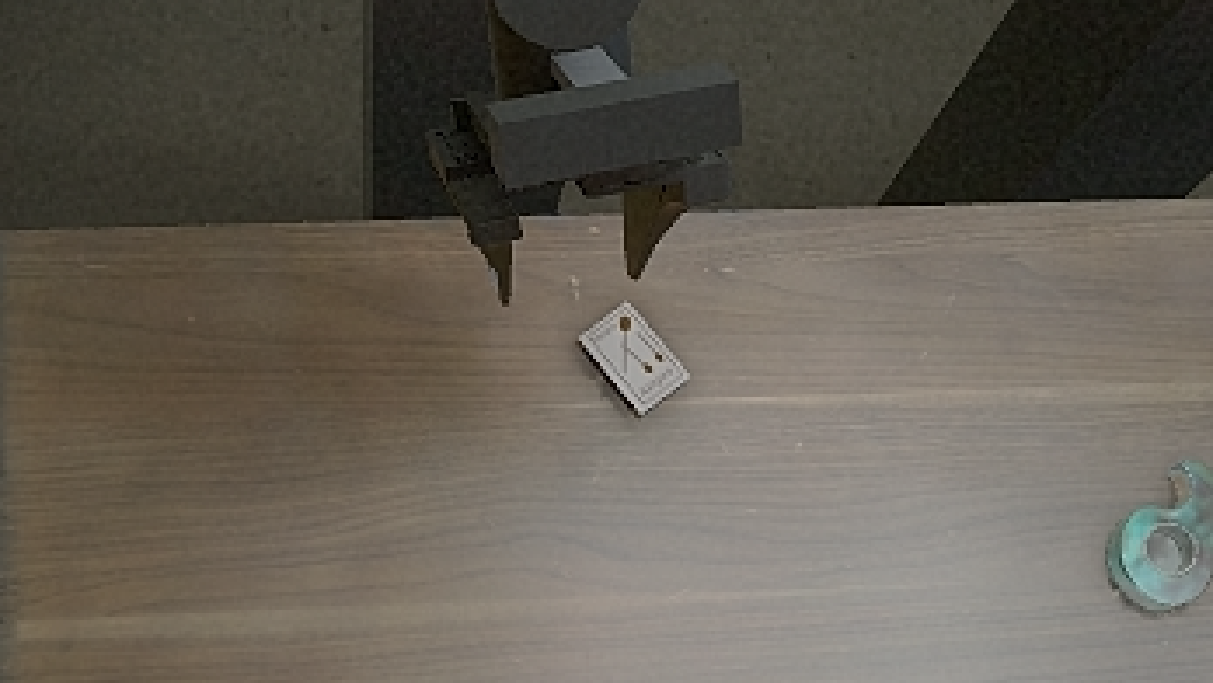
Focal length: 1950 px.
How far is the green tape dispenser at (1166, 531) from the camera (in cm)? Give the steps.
Actual size ≈ 5.0 cm
Edge pixels: (1142, 508), (1212, 575)
Apparent size = √((1212 − 1142)² + (575 − 508)²) = 97 px
Depth = focal length × actual size ÷ apparent size = 1950 × 5.0 ÷ 97 = 100.5 cm
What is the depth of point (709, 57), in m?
2.066
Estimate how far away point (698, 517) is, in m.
1.039
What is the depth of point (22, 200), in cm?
197.6
